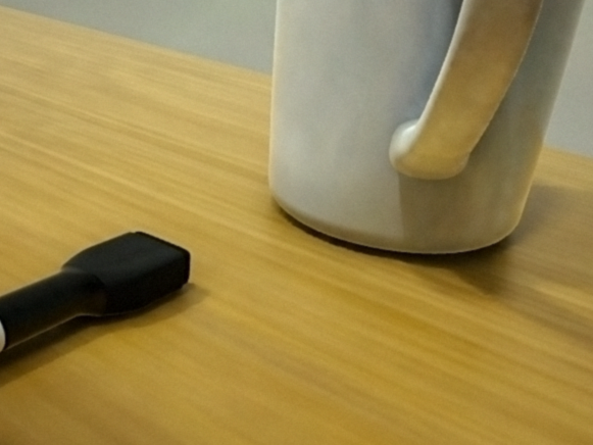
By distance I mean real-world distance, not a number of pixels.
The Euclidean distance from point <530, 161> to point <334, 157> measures 5.7cm.
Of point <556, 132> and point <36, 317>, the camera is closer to point <36, 317>.
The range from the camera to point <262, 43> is 61.9cm.
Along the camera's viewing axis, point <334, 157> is 20.0cm out.
